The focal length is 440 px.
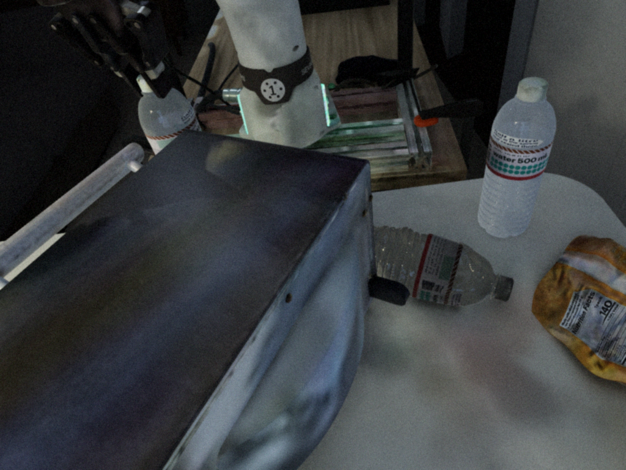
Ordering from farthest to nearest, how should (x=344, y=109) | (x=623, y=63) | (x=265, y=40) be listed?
(x=623, y=63) → (x=344, y=109) → (x=265, y=40)

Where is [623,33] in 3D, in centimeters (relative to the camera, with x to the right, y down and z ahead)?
(71.8, -46.5, 101.4)

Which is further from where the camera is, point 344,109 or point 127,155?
point 344,109

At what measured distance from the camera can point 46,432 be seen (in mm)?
238

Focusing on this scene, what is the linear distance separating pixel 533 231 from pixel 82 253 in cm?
51.0

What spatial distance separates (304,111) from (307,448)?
0.542 meters

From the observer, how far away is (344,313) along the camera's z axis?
0.333 metres

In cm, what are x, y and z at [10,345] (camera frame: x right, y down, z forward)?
(-19.7, 7.2, 28.5)

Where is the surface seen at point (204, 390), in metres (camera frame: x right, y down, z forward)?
(-0.060, 0.086, 0.241)

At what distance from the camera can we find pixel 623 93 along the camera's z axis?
41.16 inches

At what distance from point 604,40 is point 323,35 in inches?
27.78

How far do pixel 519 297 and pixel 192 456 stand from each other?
15.61 inches

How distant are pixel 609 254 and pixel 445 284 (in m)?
0.170

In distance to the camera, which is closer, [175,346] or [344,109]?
[175,346]

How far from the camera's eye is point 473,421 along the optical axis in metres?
0.408

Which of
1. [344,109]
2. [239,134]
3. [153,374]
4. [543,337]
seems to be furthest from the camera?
[344,109]

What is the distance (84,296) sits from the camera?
306mm

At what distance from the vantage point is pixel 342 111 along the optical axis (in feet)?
2.963

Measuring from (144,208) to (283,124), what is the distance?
405mm

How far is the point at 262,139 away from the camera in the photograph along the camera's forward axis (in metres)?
0.758

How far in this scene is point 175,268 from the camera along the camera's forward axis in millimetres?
311

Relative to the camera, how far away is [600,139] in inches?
45.58

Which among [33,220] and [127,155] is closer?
[33,220]
